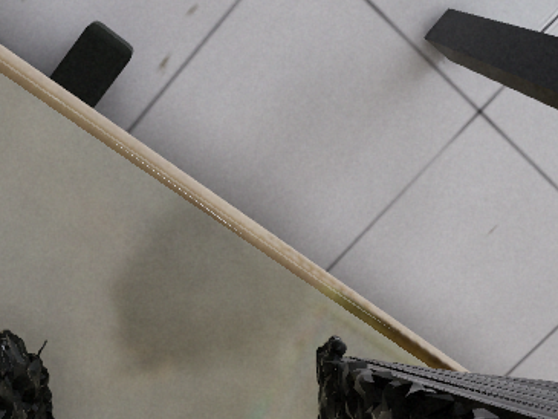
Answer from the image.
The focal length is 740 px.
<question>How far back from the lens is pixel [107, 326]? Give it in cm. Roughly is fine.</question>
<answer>From the lens, pixel [107, 326] is about 11 centimeters away.</answer>
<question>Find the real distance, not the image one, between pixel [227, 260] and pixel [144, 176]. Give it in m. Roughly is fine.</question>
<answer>The vector from pixel [227, 260] to pixel [144, 176] has a length of 0.02 meters.</answer>
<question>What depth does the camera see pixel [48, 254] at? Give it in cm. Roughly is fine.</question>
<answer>Pixel [48, 254] lies at roughly 10 centimeters from the camera.</answer>
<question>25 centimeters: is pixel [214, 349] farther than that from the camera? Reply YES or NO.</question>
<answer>NO</answer>
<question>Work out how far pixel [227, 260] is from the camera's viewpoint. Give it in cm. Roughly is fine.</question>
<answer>Measured from the camera, pixel [227, 260] is 11 centimeters away.</answer>
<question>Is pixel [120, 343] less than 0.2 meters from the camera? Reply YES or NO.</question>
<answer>YES</answer>
